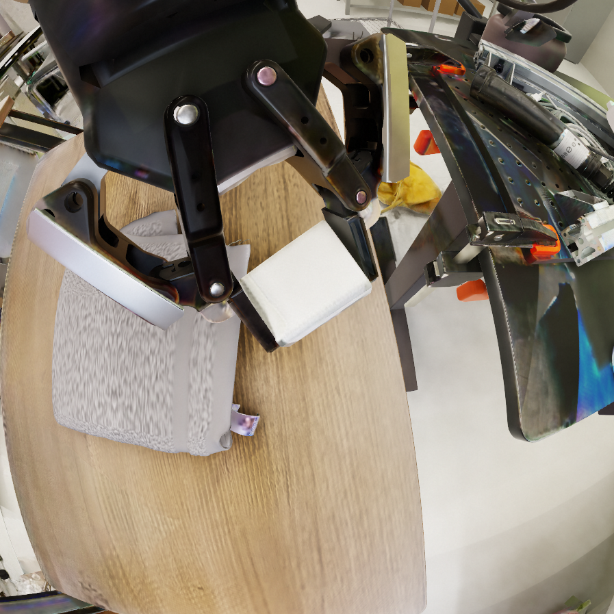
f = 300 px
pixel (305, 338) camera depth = 9 inches
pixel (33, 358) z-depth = 9 inches
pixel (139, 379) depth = 8 inches
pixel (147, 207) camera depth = 10 inches
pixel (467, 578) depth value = 27 inches
